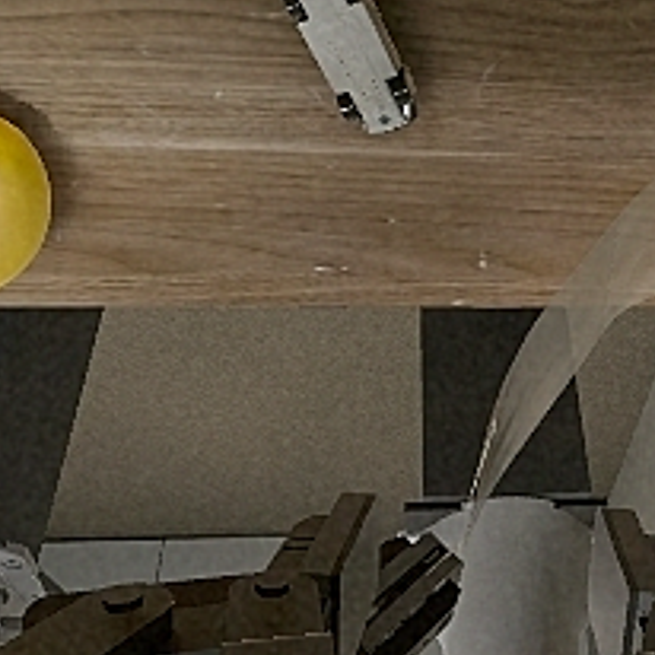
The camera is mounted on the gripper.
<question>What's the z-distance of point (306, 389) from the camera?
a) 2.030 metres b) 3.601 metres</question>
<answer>a)</answer>
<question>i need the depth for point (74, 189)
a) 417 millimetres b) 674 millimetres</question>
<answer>a)</answer>
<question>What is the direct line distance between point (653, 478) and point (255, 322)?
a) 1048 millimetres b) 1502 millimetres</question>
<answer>a)</answer>
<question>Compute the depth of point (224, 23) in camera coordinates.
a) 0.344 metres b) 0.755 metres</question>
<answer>a)</answer>
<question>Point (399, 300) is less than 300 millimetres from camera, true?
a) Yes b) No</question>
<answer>b)</answer>
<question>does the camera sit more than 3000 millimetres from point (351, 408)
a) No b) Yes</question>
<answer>a)</answer>
